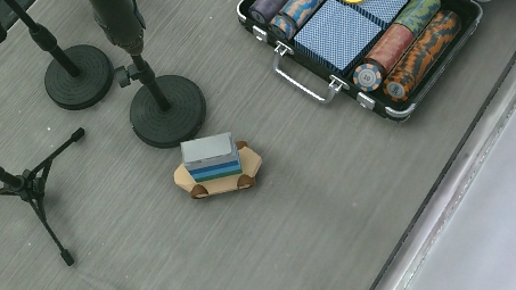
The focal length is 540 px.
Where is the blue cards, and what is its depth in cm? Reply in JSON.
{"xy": [344, 29], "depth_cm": 78.1}
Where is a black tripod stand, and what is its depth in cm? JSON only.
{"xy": [27, 190], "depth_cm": 71.8}
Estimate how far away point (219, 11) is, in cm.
86.0
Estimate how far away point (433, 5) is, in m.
0.763
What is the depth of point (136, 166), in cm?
77.5
